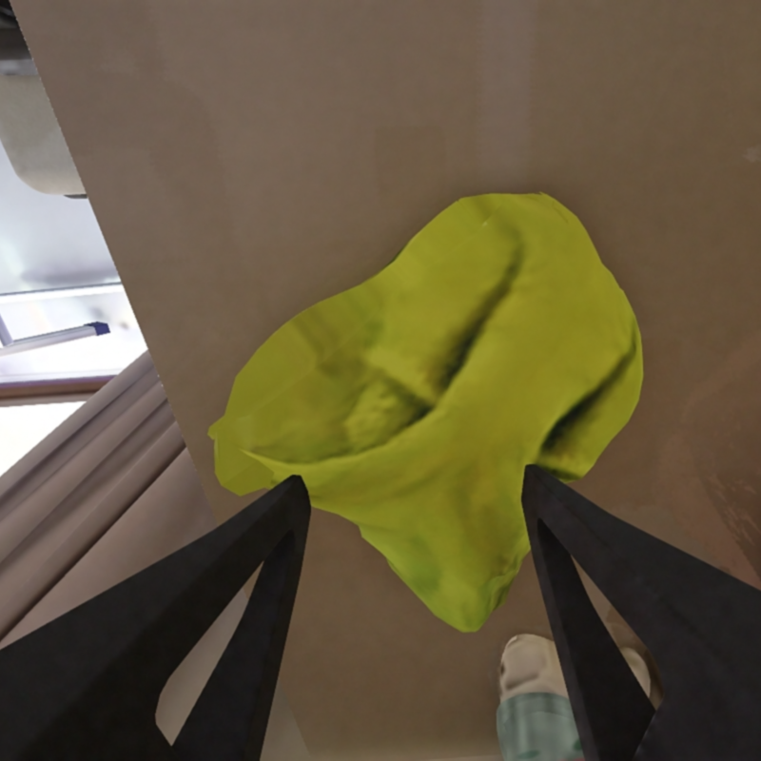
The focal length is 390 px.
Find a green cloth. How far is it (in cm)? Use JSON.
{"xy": [476, 340], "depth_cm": 10.5}
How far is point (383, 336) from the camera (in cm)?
9.6
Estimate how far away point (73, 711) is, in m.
0.039
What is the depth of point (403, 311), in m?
0.098
